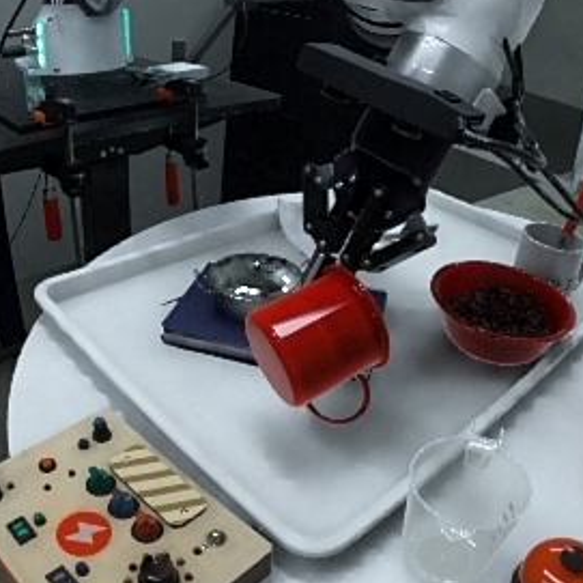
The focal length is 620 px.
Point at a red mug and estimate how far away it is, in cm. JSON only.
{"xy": [306, 319], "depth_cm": 43.9}
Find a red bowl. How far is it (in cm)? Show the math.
Position in the image: (454, 276)
Edges: (430, 291), (563, 335)
Size in pixels = √((563 − 430)² + (335 − 291)²) = 140 px
Actual size ≈ 14.3 cm
Depth = focal length × actual size / size in pixels = 620 × 14.3 / 140 = 63.3 cm
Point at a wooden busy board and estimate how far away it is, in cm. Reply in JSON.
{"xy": [102, 549], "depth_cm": 36.1}
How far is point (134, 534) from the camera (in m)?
0.375
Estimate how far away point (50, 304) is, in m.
0.590
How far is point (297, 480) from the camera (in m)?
0.473
